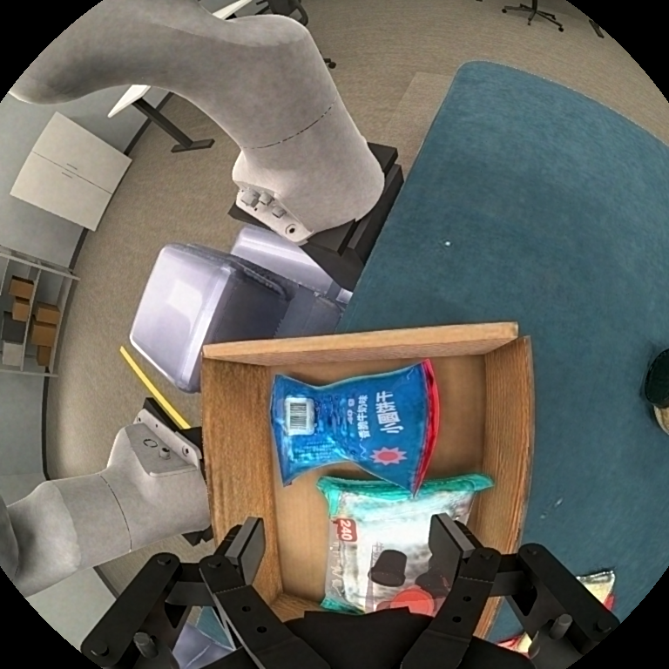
1. Give the depth of the blue snack bag @ (369, 429) relative to the camera.
21.5 cm.
2. Which of these is closer to the viewer: point (280, 560) or point (388, 378)?
Point (388, 378).
3. What depth does the camera see point (199, 83) at?
11.8 cm.
4. Compared with point (535, 96), is point (281, 107) closer to the camera? True or false?
True.
5. From where this photo was taken, how far away is point (141, 513)?
22.6 cm.
